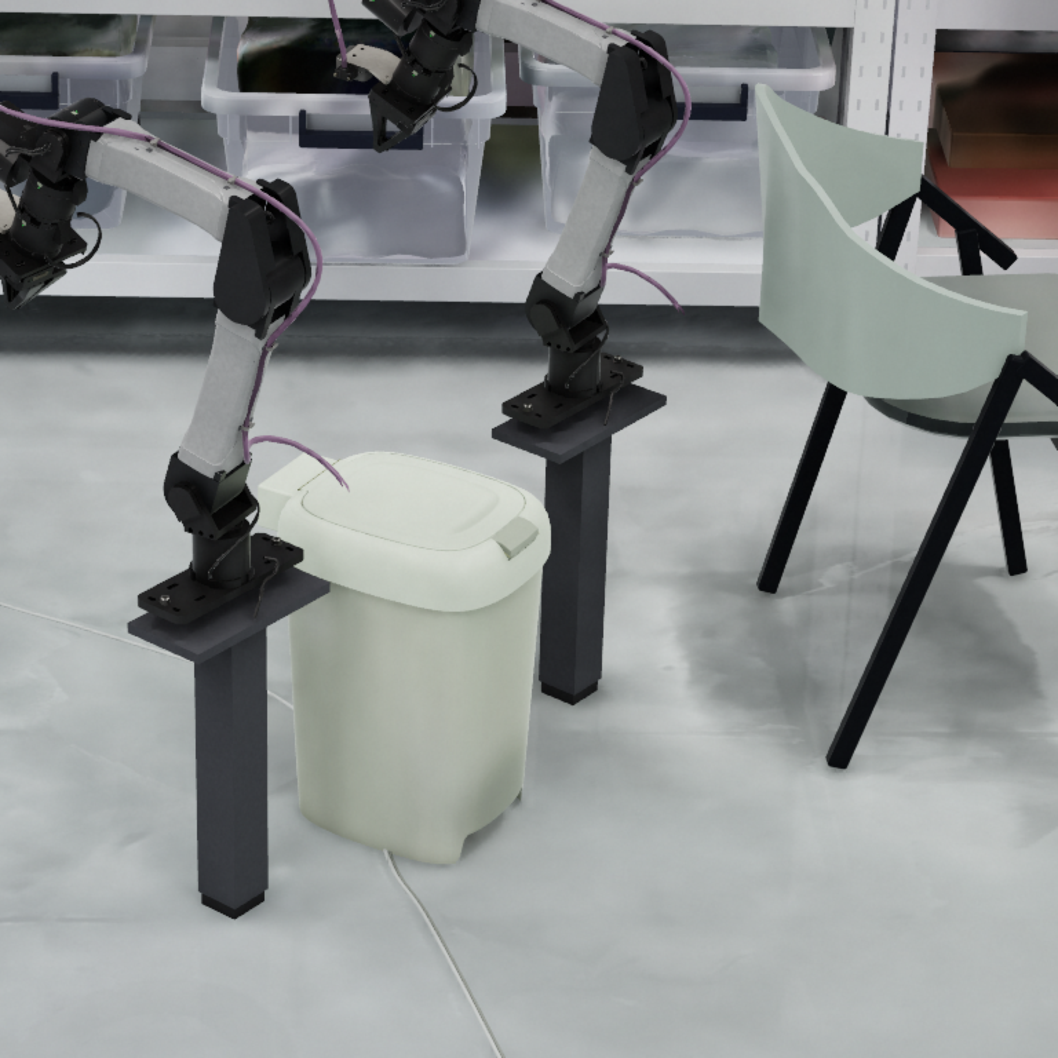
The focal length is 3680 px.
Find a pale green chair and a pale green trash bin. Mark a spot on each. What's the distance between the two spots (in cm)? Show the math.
Pale green chair: pixel (861, 323), depth ≈ 415.5 cm
Pale green trash bin: pixel (419, 656), depth ≈ 408.7 cm
Gap in the image plane ≈ 62.3 cm
Depth gap = 415.5 - 408.7 = 6.8 cm
Total distance = √(gap in the image plane² + depth gap²) = √(62.3² + 6.8²) = 62.7 cm
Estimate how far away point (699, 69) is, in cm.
518.4
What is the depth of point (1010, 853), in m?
4.276
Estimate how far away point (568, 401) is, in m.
4.349
